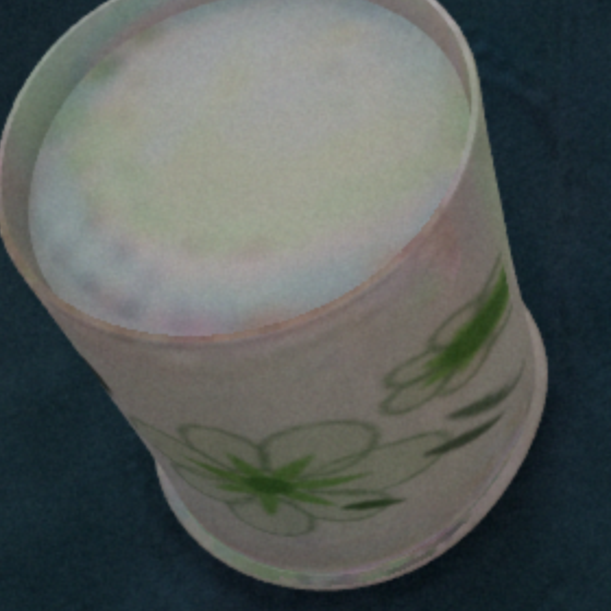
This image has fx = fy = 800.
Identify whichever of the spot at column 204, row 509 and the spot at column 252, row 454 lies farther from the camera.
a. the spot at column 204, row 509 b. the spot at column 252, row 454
a. the spot at column 204, row 509
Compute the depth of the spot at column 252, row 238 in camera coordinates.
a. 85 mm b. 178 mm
a. 85 mm
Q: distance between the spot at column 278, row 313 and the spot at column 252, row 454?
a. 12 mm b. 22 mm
b. 22 mm
